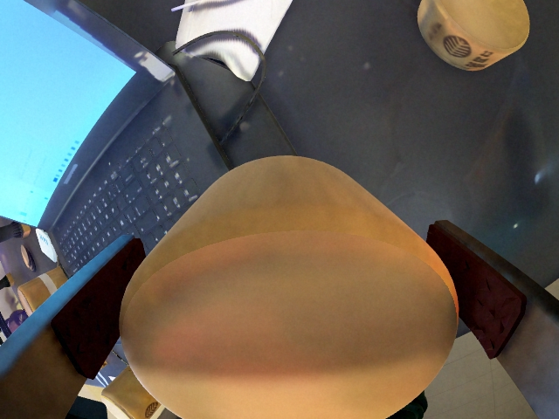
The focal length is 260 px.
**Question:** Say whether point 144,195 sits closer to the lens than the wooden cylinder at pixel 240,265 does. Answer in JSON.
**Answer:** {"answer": false}

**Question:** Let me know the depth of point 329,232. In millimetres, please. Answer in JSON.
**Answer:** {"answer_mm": 38}

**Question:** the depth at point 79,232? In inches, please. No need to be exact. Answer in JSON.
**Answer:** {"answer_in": 12}

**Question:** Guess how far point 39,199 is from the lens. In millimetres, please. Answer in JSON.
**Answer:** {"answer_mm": 272}

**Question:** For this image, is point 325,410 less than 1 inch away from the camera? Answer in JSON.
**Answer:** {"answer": false}

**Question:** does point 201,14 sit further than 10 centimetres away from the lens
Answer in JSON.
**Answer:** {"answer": true}

